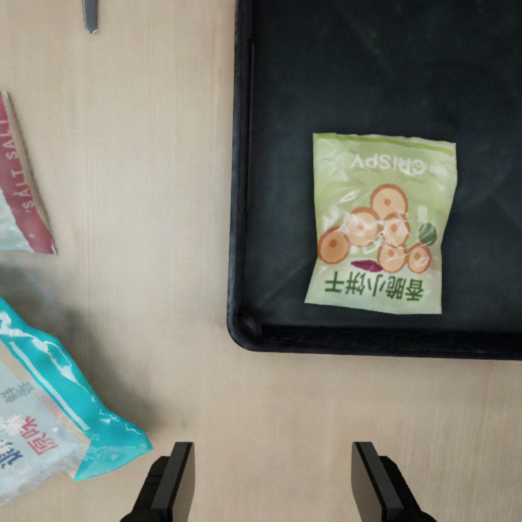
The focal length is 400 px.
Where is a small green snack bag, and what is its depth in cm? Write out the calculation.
Location: (390, 230)
Opposite edges: (377, 311), (386, 135)
Size in the image = √((386 − 377)² + (311 − 135)²) = 176 px
Actual size ≈ 11.2 cm
Depth = focal length × actual size ÷ size in the image = 400 × 11.2 ÷ 176 = 25.5 cm
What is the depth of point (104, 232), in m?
0.277
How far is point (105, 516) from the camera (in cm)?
31.1
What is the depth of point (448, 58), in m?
0.256
